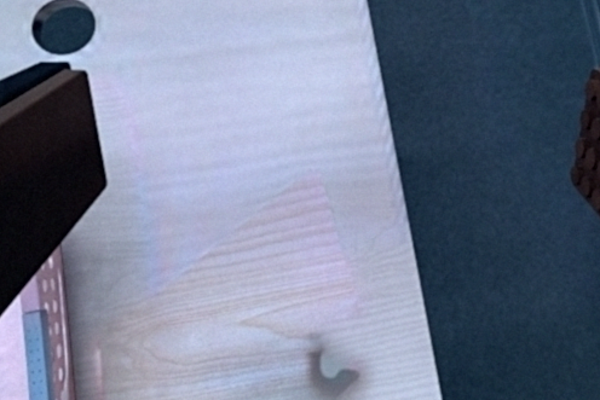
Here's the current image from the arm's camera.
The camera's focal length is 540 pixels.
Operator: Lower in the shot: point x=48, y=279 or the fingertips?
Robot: Point x=48, y=279
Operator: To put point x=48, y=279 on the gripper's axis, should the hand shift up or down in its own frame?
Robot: Down
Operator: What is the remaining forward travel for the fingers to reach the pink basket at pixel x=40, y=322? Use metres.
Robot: 0.164 m
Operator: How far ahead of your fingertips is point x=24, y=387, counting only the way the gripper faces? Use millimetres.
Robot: 193 mm
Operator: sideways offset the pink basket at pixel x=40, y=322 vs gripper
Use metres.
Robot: Left: 0.175 m
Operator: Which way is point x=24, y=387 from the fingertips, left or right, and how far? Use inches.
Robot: Left: 8.6 in
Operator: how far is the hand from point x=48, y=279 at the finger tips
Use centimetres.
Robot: 35.9 cm
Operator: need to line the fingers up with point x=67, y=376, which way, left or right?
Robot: Left
